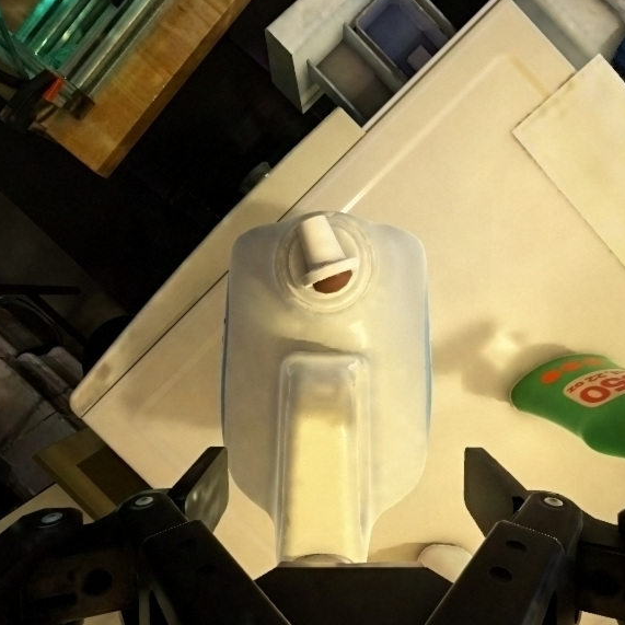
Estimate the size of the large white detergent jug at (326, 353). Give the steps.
Physical size ≈ 17.1 cm
Edges: (326, 210), (326, 553)
Size in the image = 553 − 210 = 343 px
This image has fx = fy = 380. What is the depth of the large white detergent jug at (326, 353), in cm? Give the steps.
Distance from the camera = focal length × physical size ÷ size in the image = 380 × 17.1 ÷ 343 = 18.9 cm
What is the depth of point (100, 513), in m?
0.49
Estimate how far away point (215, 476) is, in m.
0.12
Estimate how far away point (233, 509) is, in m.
0.45
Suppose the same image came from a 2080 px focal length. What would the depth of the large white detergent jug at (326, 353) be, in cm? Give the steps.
Distance from the camera = focal length × physical size ÷ size in the image = 2080 × 17.1 ÷ 343 = 103.7 cm
